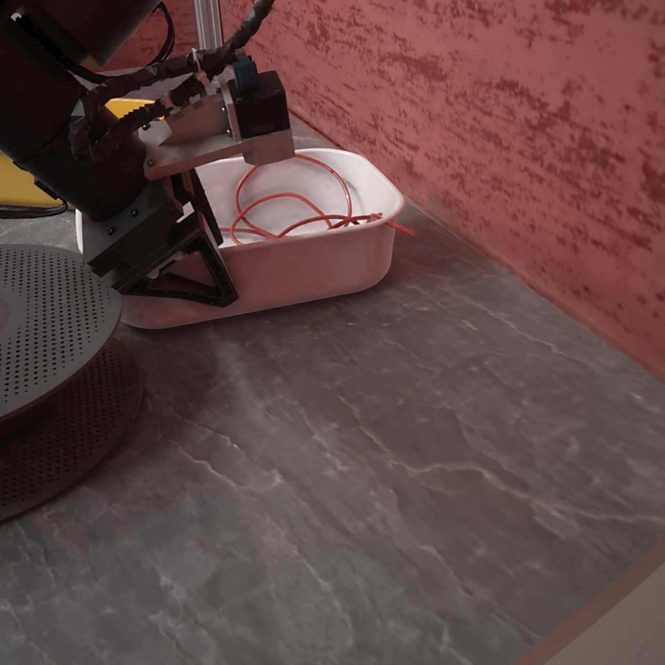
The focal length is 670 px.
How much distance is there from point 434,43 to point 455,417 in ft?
1.171

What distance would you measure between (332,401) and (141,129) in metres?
0.207

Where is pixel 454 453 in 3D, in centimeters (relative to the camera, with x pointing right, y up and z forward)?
(7.1, -7.0, 38.8)

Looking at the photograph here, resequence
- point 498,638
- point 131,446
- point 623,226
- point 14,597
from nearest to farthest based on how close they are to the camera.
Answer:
point 498,638
point 14,597
point 131,446
point 623,226

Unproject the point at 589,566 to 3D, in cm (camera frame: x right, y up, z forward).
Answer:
(12.5, -11.4, 32.6)

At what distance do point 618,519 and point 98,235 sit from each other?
1.073 ft

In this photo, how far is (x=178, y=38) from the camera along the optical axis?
1166 mm

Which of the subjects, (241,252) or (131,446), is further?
(241,252)

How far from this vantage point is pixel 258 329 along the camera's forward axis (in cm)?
49.3

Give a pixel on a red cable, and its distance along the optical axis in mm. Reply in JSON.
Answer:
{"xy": [340, 224], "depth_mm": 502}

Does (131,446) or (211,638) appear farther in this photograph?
(131,446)

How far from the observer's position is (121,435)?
400 millimetres

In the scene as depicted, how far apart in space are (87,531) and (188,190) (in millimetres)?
201

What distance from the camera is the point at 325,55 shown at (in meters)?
0.806

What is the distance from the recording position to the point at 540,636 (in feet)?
0.976

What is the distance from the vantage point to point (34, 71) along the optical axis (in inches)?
13.22

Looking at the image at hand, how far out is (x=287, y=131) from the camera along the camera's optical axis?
398 mm

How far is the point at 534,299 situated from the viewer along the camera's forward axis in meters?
0.519
